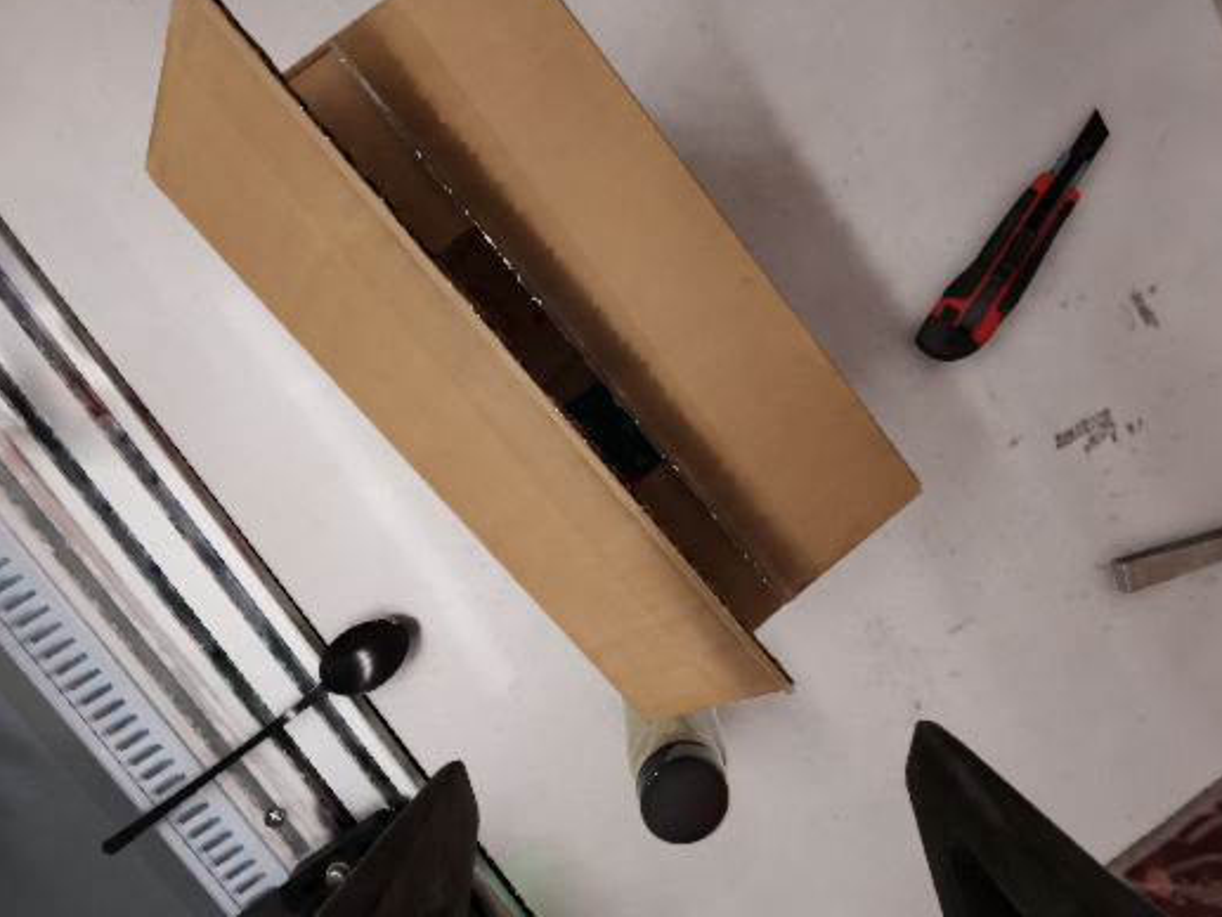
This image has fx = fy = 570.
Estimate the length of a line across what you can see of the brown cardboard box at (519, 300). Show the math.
Real size ~ 12.9 cm
Edges: (377, 429), (680, 156)
Size in the image = sqrt((680 - 377)**2 + (429 - 156)**2) = 408 px
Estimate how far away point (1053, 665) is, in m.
0.401
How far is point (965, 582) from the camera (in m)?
0.388
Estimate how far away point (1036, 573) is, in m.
0.395
